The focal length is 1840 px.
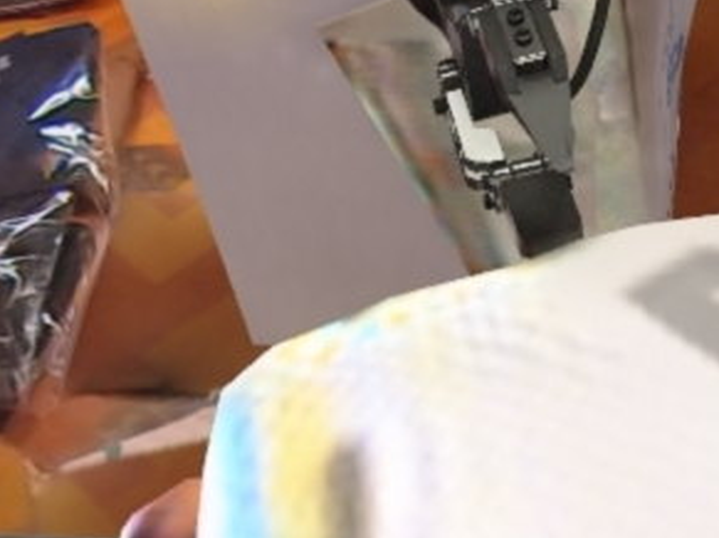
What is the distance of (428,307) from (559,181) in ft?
0.33

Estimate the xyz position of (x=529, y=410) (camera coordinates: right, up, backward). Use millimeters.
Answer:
(44, -37, -478)

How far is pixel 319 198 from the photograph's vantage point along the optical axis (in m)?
1.58

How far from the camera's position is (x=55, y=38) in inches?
80.41

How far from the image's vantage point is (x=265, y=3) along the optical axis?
1.40m

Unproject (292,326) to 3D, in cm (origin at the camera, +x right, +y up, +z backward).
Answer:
(-6.3, -5.5, -172.9)

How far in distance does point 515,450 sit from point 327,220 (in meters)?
1.14

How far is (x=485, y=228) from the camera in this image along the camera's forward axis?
5.083ft

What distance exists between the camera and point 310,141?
1.52m

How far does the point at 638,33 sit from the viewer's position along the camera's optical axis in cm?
142.3

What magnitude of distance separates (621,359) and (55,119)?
1.52 m

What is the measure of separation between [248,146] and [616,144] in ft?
0.98

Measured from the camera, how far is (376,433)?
1.574 ft

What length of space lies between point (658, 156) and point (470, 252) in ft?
0.57

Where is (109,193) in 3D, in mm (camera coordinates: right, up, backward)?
(-258, 79, -1898)

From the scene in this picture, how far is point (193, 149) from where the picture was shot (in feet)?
5.08

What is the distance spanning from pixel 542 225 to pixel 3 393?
1221 millimetres

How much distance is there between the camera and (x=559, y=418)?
18.70 inches
